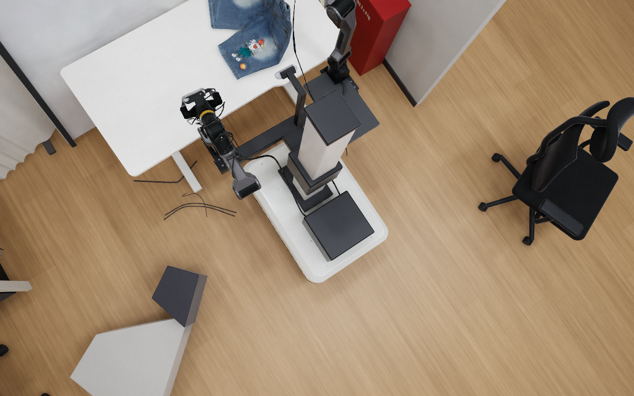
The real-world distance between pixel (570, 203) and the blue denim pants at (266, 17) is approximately 1.90 m.
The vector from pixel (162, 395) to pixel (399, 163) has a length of 1.89 m.
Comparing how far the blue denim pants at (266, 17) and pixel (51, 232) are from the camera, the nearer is the blue denim pants at (266, 17).
